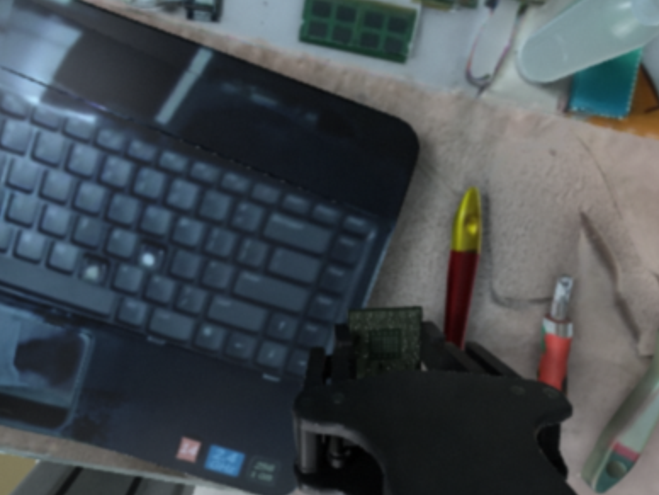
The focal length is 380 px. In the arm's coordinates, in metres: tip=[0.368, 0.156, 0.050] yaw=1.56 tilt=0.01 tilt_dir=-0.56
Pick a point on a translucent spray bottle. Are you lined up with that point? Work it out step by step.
Translucent spray bottle: at (554, 53)
Spot straight below the gripper: (364, 299)
Offset right in the image ≈ 0.100 m
Offset up in the image ≈ 0.148 m
Image right, in the arm's axes = (cos(yaw), sin(yaw)) = (cos(1.56), sin(1.56)) = (0.011, 1.000)
Image up, in the arm's axes = (-sin(yaw), cos(yaw)) = (-1.000, 0.011)
Move = offset right × image right + offset up × image up = 0.100 × (0.011, 1.000) + 0.148 × (-1.000, 0.011) = (-0.147, 0.102) m
Target = tip + move = (0.368, 0.156) + (-0.147, 0.102) = (0.221, 0.258) m
Distance to move = √((-0.147)² + 0.102²) = 0.179 m
Lined up (within 0.02 m)? 0.179 ≥ 0.02, so no
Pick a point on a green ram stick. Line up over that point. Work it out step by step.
Green ram stick: at (394, 16)
Spot straight below the gripper: (364, 299)
Offset right in the image ≈ 0.018 m
Offset up in the image ≈ 0.178 m
Image right, in the arm's axes = (cos(yaw), sin(yaw)) = (cos(1.56), sin(1.56)) = (0.011, 1.000)
Image up, in the arm's axes = (-sin(yaw), cos(yaw)) = (-1.000, 0.011)
Move = offset right × image right + offset up × image up = 0.018 × (0.011, 1.000) + 0.178 × (-1.000, 0.011) = (-0.178, 0.020) m
Target = tip + move = (0.368, 0.156) + (-0.178, 0.020) = (0.190, 0.176) m
Distance to move = √((-0.178)² + 0.020²) = 0.179 m
Lined up before moving (within 0.02 m)? 0.179 ≥ 0.02, so no
